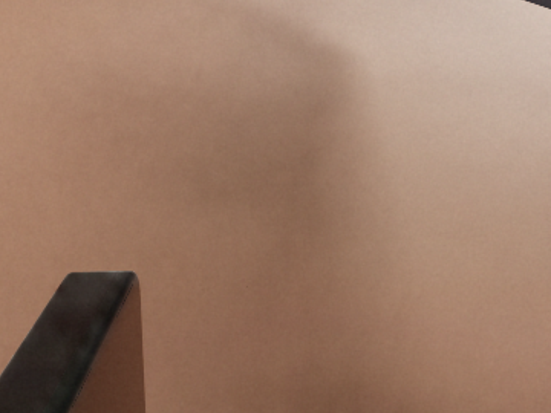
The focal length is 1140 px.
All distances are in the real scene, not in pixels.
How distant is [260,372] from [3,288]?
0.118 m

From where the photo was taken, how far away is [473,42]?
536 millimetres

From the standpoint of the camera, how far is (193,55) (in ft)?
1.777

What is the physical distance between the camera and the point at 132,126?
20.88 inches

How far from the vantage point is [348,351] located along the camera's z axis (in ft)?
1.600

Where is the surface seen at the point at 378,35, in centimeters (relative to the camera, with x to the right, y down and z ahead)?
(4.9, -8.1, 54.0)

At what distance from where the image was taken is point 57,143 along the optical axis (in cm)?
53.0

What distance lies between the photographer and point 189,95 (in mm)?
534

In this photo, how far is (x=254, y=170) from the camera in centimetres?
51.9

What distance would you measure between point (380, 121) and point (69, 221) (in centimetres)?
14.7

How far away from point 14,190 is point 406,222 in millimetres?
176

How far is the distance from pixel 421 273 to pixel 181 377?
0.367 feet

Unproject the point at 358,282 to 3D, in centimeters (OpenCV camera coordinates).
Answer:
(3.6, 3.3, 49.8)

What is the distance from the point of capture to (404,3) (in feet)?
1.790

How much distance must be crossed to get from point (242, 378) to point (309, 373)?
0.028m

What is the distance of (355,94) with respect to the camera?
53.0cm

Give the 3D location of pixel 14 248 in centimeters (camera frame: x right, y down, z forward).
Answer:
(-11.4, 1.8, 51.3)

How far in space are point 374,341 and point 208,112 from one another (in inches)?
5.19
